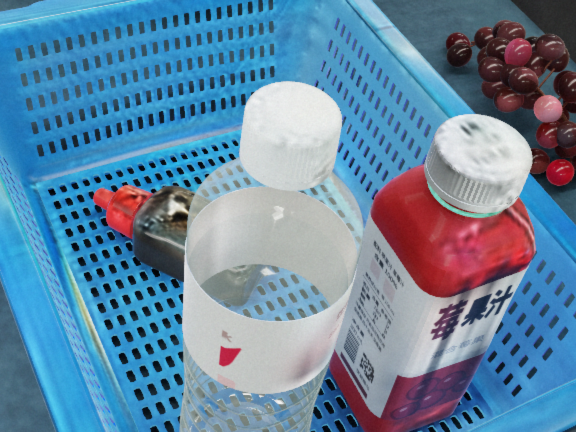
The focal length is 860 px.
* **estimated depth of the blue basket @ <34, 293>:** 0.365 m
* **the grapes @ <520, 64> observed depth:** 0.588 m
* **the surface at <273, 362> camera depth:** 0.325 m
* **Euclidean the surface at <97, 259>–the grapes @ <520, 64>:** 0.312 m
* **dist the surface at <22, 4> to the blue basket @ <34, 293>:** 0.371 m
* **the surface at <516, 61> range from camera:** 0.586 m
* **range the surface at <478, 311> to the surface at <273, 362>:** 0.102 m
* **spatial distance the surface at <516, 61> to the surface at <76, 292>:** 0.329 m
